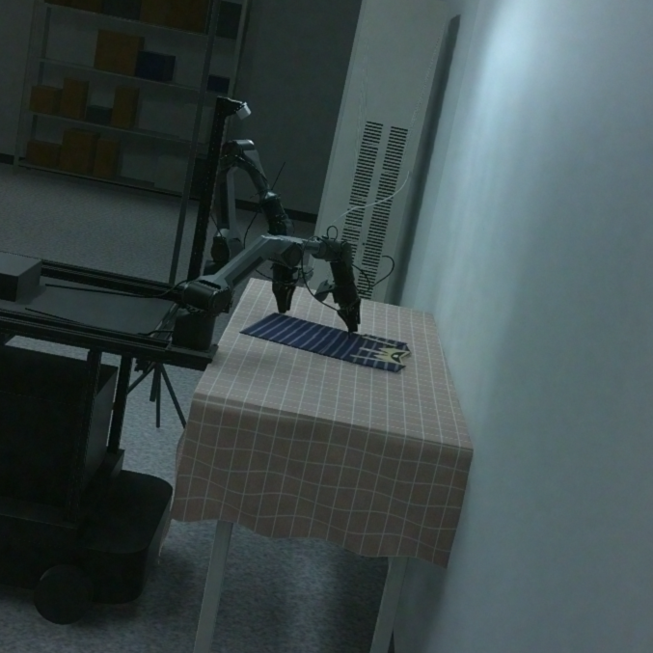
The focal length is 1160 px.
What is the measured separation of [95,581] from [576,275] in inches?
64.26

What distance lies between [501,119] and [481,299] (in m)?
0.539

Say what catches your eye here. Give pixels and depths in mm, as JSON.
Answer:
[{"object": "polo shirt", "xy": [370, 355], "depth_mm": 3025}]

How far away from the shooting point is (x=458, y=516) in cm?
247.9

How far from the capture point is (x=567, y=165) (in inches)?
80.91

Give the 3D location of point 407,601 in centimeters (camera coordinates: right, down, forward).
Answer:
(21.1, 71.7, 302.7)

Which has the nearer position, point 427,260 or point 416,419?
point 416,419

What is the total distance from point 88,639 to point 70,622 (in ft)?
0.229

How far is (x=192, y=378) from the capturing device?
198.58 inches

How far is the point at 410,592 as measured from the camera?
3.005m

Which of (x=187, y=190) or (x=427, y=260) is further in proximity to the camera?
(x=427, y=260)

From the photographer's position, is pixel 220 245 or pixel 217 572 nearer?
pixel 217 572

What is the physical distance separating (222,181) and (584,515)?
1951 mm

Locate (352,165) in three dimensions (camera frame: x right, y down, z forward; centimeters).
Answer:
(10.8, -66.7, 480.4)

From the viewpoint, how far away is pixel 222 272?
9.068 ft

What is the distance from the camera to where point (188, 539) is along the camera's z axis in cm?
350.4

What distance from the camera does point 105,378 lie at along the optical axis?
314.4 centimetres

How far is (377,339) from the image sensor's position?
125.62 inches
